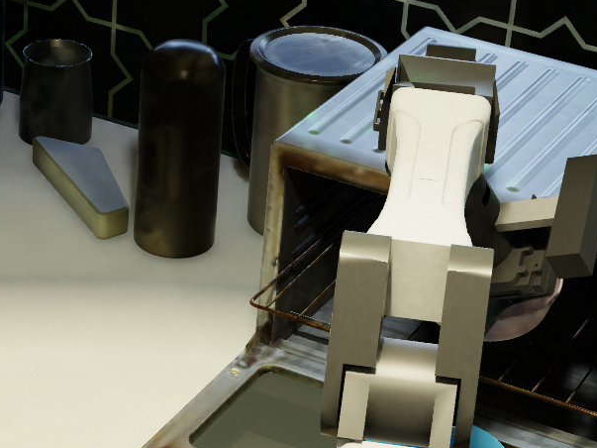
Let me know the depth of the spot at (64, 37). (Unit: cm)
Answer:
240 cm
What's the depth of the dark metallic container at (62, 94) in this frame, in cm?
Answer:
231 cm
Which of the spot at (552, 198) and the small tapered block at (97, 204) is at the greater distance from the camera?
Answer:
the small tapered block at (97, 204)
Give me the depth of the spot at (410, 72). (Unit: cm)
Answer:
152 cm
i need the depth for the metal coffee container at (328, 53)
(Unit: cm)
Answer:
216 cm
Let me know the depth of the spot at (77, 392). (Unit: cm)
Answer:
193 cm
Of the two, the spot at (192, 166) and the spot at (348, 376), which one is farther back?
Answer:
the spot at (192, 166)
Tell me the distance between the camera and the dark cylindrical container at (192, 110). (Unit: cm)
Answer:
208 cm
